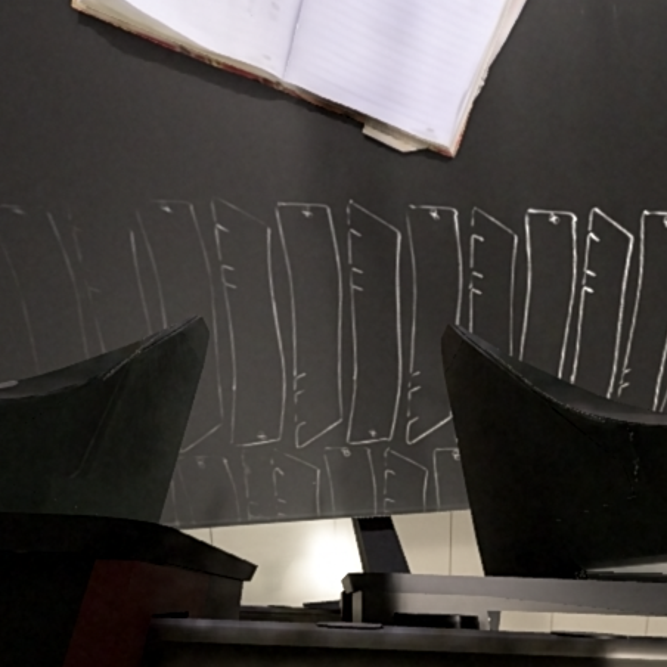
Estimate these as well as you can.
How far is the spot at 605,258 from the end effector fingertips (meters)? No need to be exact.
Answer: 0.38 m
